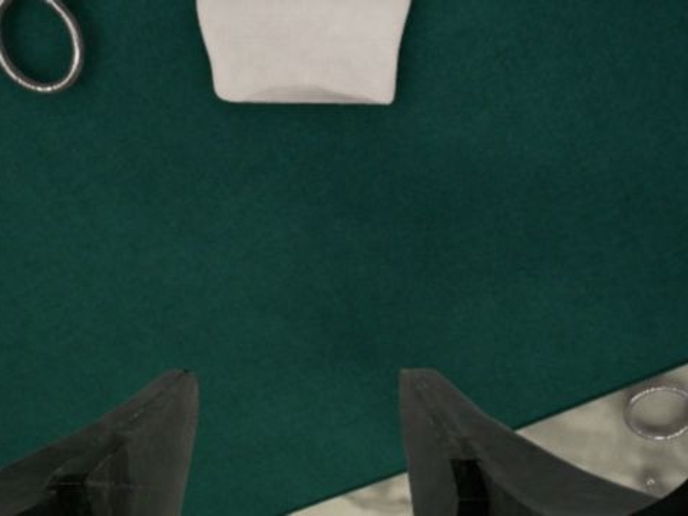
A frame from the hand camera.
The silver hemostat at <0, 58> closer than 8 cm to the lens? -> nope
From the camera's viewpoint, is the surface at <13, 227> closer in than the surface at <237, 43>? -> nope
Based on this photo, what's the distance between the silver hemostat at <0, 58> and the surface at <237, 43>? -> roughly 5.9 cm
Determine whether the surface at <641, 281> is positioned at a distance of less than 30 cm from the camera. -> yep
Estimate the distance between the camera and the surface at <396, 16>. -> roughly 15.9 cm
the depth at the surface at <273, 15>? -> roughly 16.1 cm
